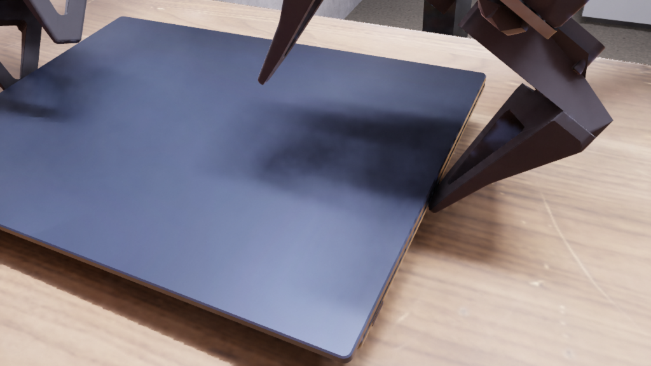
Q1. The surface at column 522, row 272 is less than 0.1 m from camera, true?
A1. No.

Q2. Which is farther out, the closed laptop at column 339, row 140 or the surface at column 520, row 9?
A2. The closed laptop at column 339, row 140.

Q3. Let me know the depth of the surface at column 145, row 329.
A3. 0.250 m.

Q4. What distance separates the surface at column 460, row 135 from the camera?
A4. 0.304 m.

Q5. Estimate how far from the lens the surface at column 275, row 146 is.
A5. 0.301 m.

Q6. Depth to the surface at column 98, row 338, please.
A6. 0.247 m.

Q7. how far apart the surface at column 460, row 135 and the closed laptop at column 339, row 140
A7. 0.068 m.

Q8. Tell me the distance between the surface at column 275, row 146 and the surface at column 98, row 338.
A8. 0.129 m.

